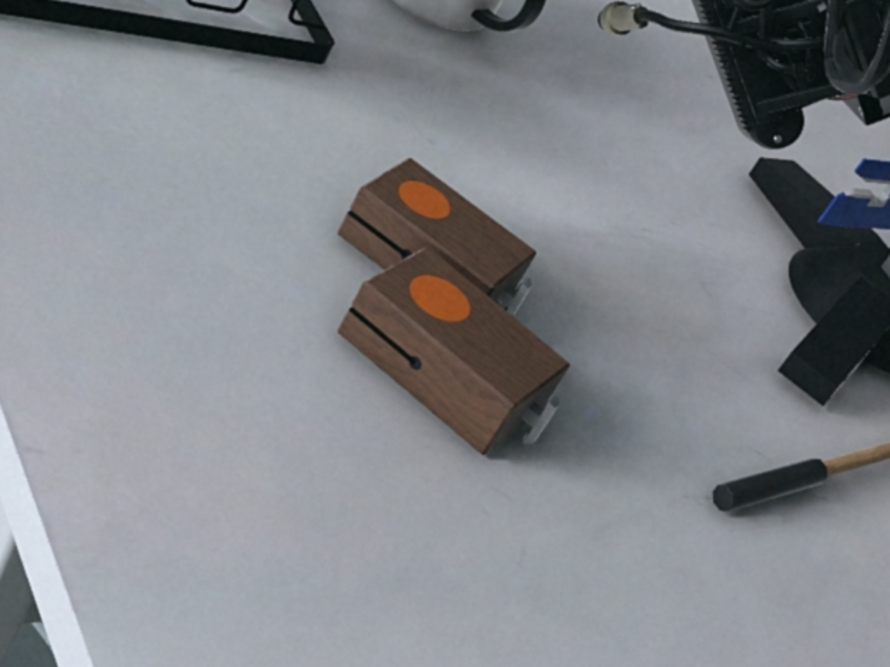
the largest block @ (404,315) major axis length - 106 mm.
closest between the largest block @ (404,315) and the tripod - The largest block.
